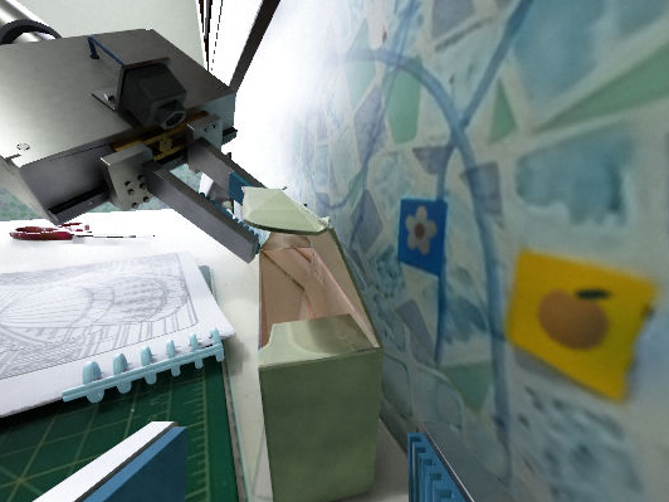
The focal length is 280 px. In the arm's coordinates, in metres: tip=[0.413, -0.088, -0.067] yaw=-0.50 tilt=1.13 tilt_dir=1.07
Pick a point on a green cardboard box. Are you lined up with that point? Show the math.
Green cardboard box: at (297, 291)
Going straight down, the gripper lands: below the picture
Offset right in the picture ≈ -0.014 m
Offset up in the picture ≈ 0.104 m
Picture right, in the arm's axes = (cos(yaw), sin(yaw)) = (cos(-0.50), sin(-0.50)) = (0.878, -0.479)
Picture up, in the arm's axes = (-sin(yaw), cos(yaw)) = (0.479, 0.878)
Move = offset right * picture right + offset up * picture up = -0.014 * (0.878, -0.479) + 0.104 * (0.479, 0.878) = (0.038, 0.098) m
Goal = tip + move = (0.413, -0.088) + (0.038, 0.098) = (0.451, 0.010) m
Length of the move = sqrt(0.038^2 + 0.098^2) = 0.105 m
Lined up (within 0.02 m)? 0.105 >= 0.02, so no
